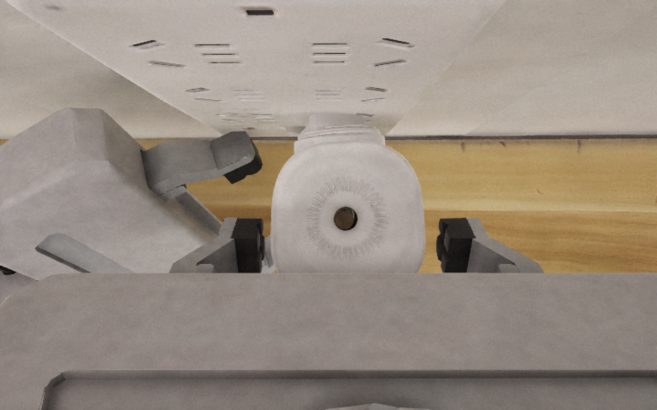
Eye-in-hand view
Pixel <575, 157> lies to the gripper's right.
Measured along the approach axis, the fingertips are short of pixel <20, 68> by 0.068m.
The depth of pixel <575, 157> is 0.424m.
For a straight-on approach to pixel <20, 68>, shift the end effector 0.155m to the left and 0.048m up.
To bring the tool in line with pixel <570, 168>, nudge it right.
Projected onto the approach axis, the distance from the fingertips to pixel <570, 168> comes to 0.218m.
